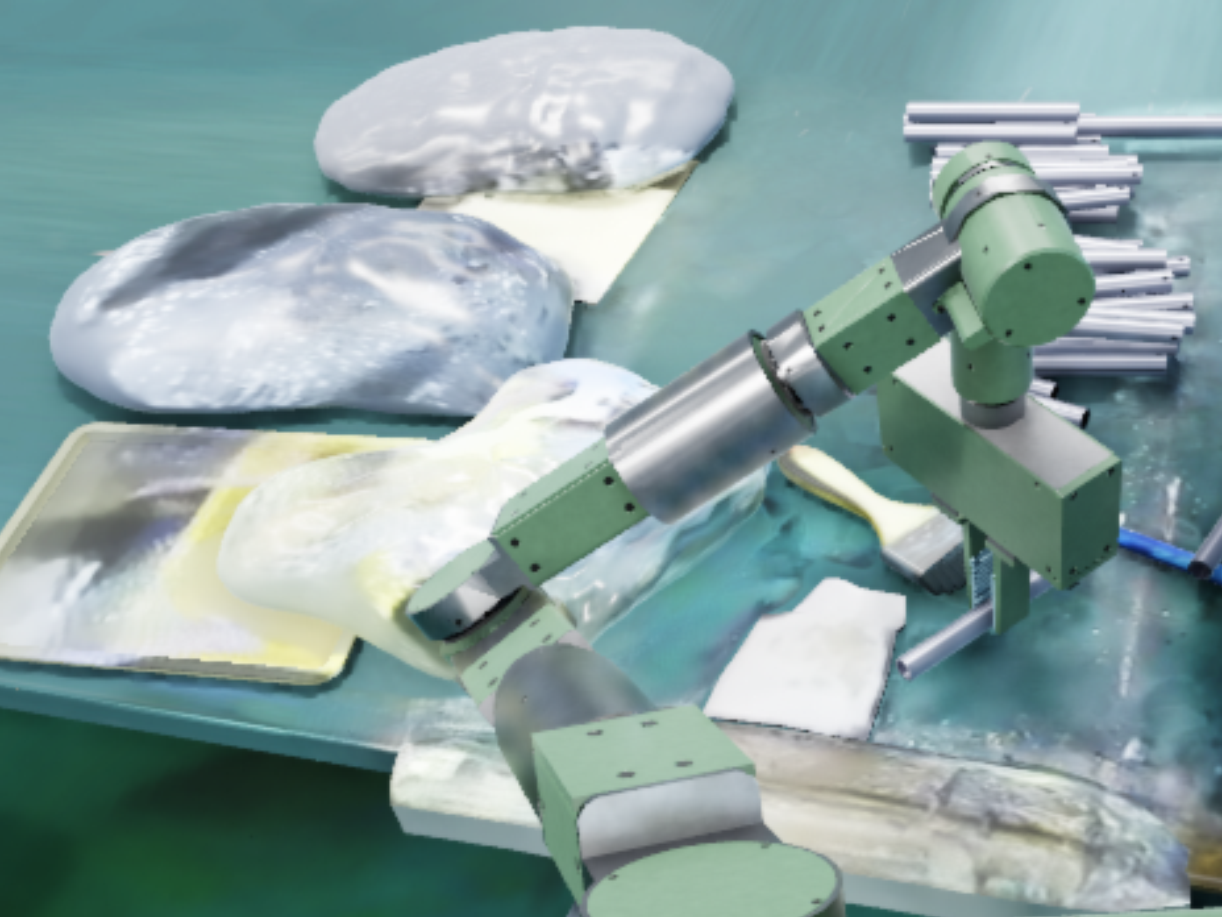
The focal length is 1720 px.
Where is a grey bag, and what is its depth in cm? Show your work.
Pixel: (380, 341)
Edges: (58, 306), (571, 311)
Size in pixels = sqrt((571 - 58)**2 + (311 - 306)**2) = 513 px
Physical size ~ 39.8 cm
Distance = focal length * physical size / size in pixels = 1720 * 39.8 / 513 = 133.4 cm
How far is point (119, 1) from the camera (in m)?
1.77
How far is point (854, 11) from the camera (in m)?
1.61
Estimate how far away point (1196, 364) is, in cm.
122.5
